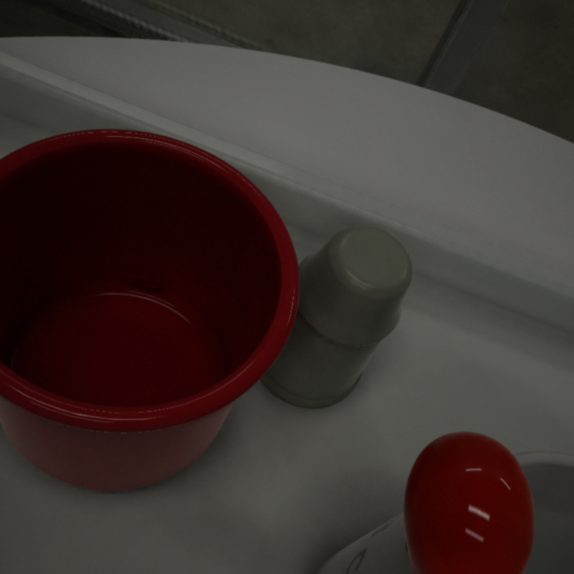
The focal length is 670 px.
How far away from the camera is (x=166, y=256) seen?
24.0 centimetres

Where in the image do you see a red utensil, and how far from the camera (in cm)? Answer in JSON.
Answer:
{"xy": [453, 513], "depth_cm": 6.3}

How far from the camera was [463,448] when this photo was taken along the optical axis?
6.7 cm

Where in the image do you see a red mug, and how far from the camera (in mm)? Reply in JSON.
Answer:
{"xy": [202, 278], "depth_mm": 240}

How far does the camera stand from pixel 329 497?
9.36 inches

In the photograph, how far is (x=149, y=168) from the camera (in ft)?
0.669

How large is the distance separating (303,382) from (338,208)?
0.080 metres

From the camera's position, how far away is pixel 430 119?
37.2 cm

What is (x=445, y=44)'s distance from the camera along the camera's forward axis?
1.199 meters

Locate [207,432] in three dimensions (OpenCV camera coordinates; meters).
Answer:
(-0.024, 0.044, 0.202)

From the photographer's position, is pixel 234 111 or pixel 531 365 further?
pixel 234 111

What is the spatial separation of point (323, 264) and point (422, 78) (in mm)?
1189

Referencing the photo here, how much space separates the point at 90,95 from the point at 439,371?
0.183 meters

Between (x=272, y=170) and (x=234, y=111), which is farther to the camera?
(x=234, y=111)

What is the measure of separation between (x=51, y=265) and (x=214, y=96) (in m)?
0.147

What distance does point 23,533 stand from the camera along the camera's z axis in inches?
8.17

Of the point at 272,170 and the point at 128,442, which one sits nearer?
the point at 128,442

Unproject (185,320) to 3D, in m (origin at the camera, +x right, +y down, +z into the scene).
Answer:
(-0.039, 0.013, 0.259)

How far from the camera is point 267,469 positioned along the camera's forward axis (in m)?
0.237
